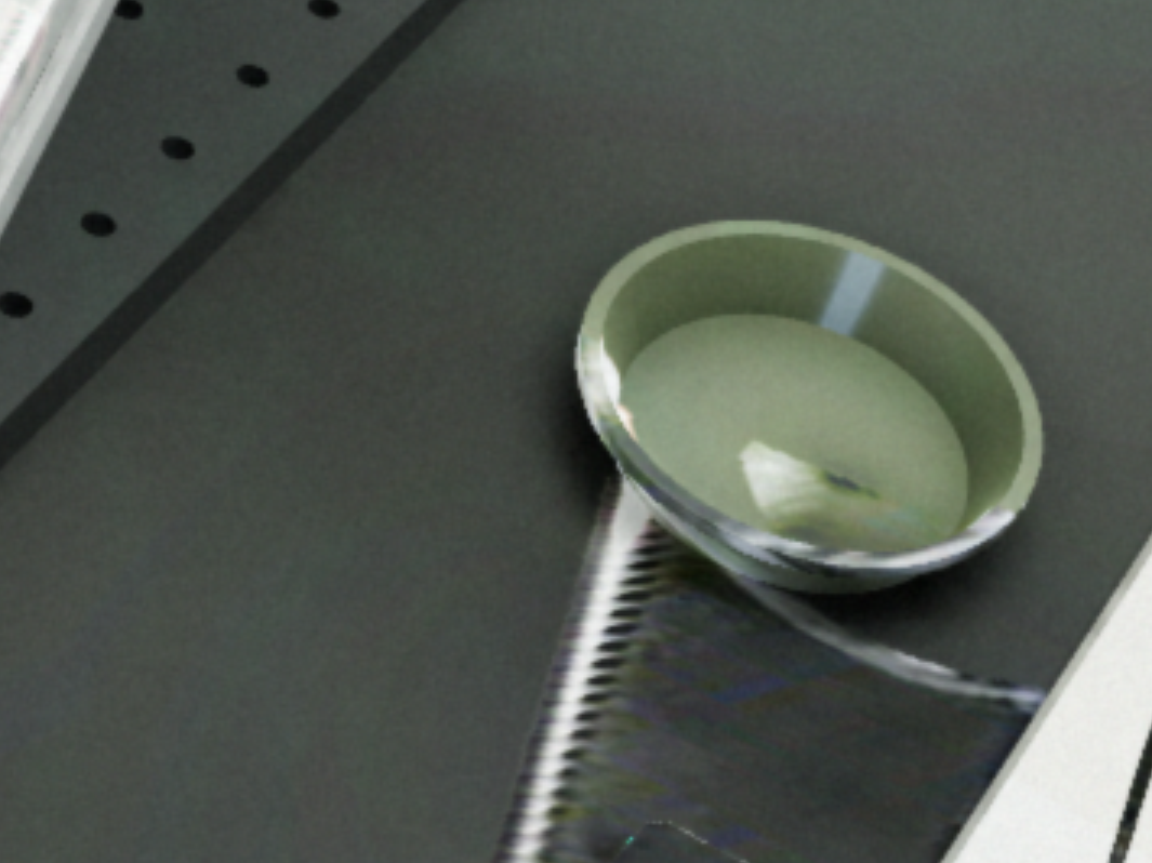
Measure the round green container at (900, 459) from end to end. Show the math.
Real span ≈ 8.2 cm
Opposite edges: (590, 301), (1018, 515)
Apparent span = √((1018 − 590)² + (515 − 301)²) = 479 px
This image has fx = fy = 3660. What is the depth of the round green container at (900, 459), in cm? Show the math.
Distance from the camera = focal length × real span ÷ apparent span = 3660 × 8.2 ÷ 479 = 62.7 cm
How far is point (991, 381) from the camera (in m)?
0.653
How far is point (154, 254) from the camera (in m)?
0.607
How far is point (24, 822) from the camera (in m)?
0.545
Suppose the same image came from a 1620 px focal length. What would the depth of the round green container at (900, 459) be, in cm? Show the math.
Distance from the camera = focal length × real span ÷ apparent span = 1620 × 8.2 ÷ 479 = 27.7 cm
